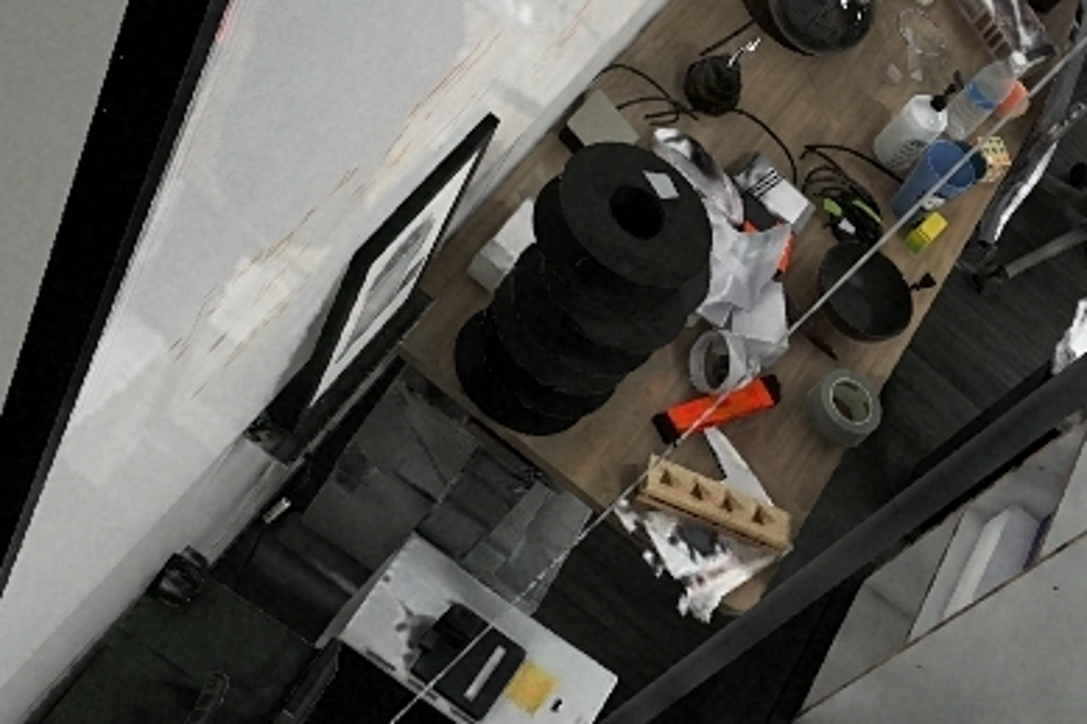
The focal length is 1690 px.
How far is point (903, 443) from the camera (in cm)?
364.9
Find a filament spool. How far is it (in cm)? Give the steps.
Pixel: (585, 359)
Edge pixels: (514, 274), (627, 374)
Span in pixels = √((627 - 514)² + (374 - 274)²) = 151 px
Actual span ≈ 18.6 cm
Depth = focal length × actual span / span in pixels = 1690 × 18.6 / 151 = 208.2 cm
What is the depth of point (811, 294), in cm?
266.4
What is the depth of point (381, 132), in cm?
131.2
